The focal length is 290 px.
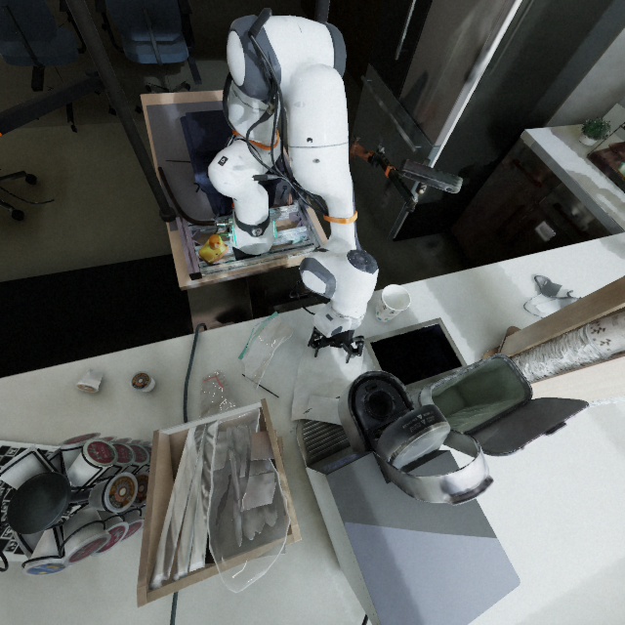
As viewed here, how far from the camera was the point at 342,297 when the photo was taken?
62.9 cm

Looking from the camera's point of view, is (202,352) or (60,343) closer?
(202,352)

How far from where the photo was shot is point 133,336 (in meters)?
1.68

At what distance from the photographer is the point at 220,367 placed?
80.1 centimetres

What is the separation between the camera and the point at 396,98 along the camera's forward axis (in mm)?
1748

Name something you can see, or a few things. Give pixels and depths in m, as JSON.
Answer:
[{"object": "single coffee pod", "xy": [94, 379], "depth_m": 0.714}, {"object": "clear zip bag", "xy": [263, 343], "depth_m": 0.779}, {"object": "coffee pod carousel", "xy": [51, 497], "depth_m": 0.363}]

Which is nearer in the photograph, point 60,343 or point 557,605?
point 557,605

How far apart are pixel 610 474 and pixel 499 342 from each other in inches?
17.08

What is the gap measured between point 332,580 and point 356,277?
25.66 inches

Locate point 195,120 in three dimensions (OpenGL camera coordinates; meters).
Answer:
(-0.450, 0.741, -1.111)

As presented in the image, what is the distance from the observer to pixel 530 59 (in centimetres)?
128.7

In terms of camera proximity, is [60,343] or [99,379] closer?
[99,379]

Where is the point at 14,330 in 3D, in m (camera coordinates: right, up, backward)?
(-1.676, -0.102, -1.618)

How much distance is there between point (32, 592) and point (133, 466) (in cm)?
37.4

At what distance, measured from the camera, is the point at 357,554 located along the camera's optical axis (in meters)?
0.39

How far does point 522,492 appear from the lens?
2.451 feet

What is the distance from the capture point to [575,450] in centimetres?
81.4

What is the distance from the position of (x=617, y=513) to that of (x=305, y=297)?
1.59 meters
